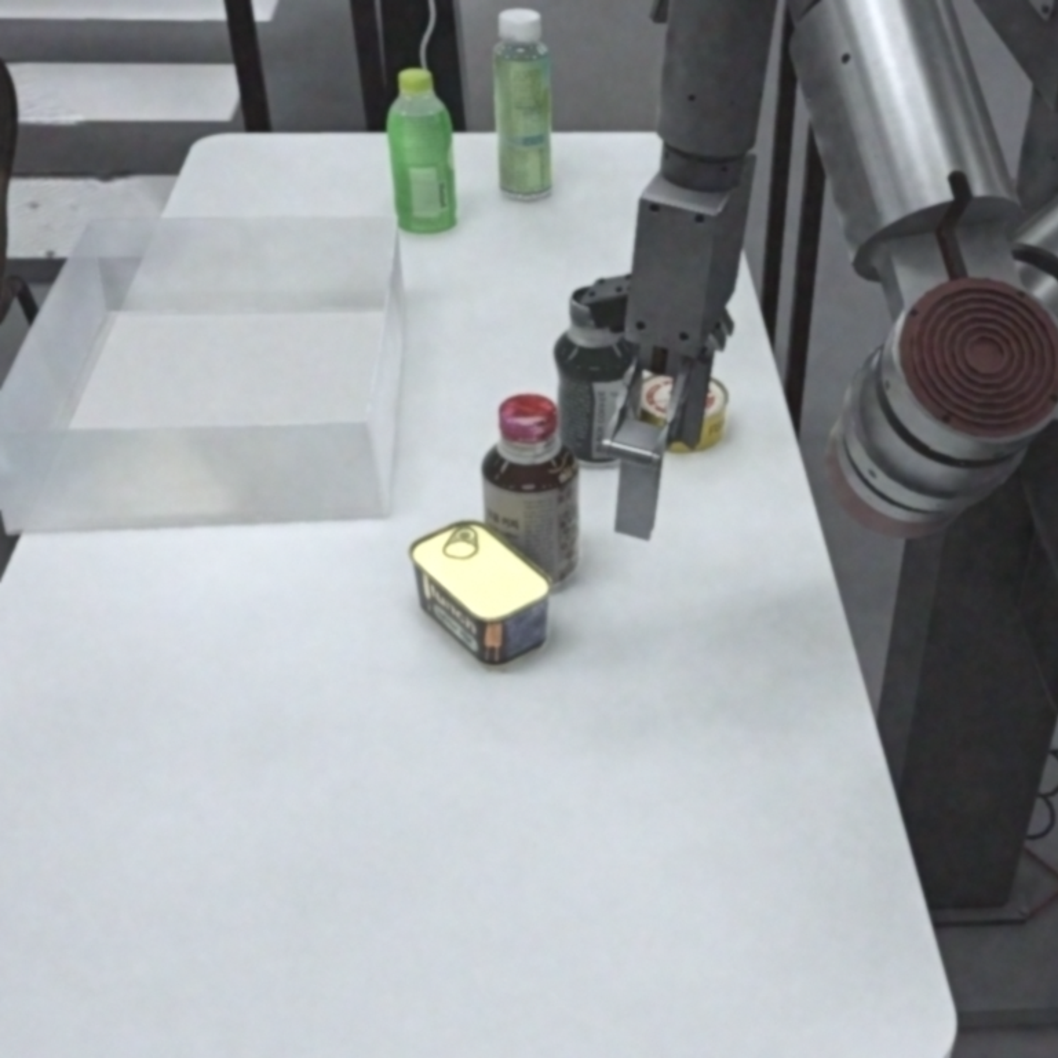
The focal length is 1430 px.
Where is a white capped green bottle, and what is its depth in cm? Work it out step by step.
Location: (514, 53)
Edges: (520, 36), (526, 199)
Size in pixels = √((526 − 520)² + (199 − 36)²) = 163 px
True size ≈ 16.5 cm
Distance = focal length × true size ÷ size in pixels = 1430 × 16.5 ÷ 163 = 144.8 cm
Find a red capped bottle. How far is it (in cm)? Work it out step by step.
Location: (542, 493)
Edges: (482, 509), (579, 507)
Size in pixels = √((579 − 482)² + (509 − 507)²) = 97 px
True size ≈ 6.5 cm
Distance = focal length × true size ÷ size in pixels = 1430 × 6.5 ÷ 97 = 95.8 cm
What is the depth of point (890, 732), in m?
1.626
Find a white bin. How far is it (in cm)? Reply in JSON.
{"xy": [193, 310], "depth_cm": 127.5}
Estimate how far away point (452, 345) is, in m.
1.252
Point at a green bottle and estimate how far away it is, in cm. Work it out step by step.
Location: (431, 192)
Edges: (416, 93), (428, 235)
Size in pixels = √((428 − 416)² + (235 − 93)²) = 143 px
True size ≈ 13.6 cm
Distance = focal length × true size ÷ size in pixels = 1430 × 13.6 ÷ 143 = 136.0 cm
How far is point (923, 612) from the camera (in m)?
1.460
